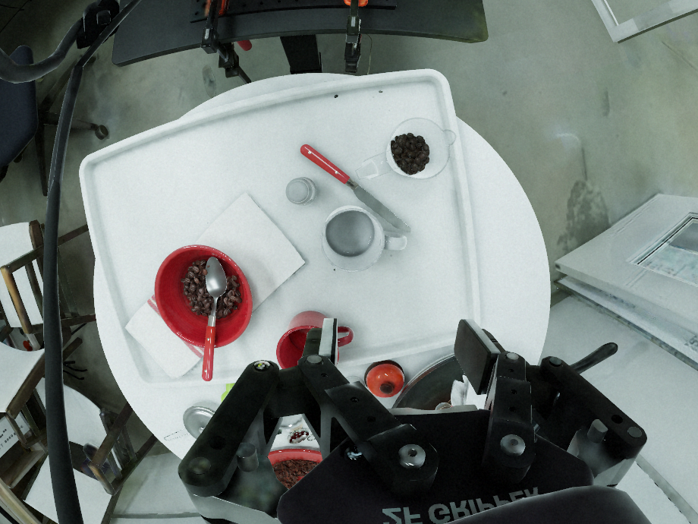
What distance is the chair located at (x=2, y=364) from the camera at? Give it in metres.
roughly 0.708 m
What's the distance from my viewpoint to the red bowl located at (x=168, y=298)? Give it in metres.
roughly 0.470 m
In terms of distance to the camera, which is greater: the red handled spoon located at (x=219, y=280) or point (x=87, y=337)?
point (x=87, y=337)
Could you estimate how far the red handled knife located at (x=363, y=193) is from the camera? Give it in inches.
roughly 19.2 in
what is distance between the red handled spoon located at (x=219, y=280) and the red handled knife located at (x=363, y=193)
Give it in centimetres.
roughly 26.4 cm
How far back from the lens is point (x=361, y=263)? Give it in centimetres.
roughly 44.6 cm
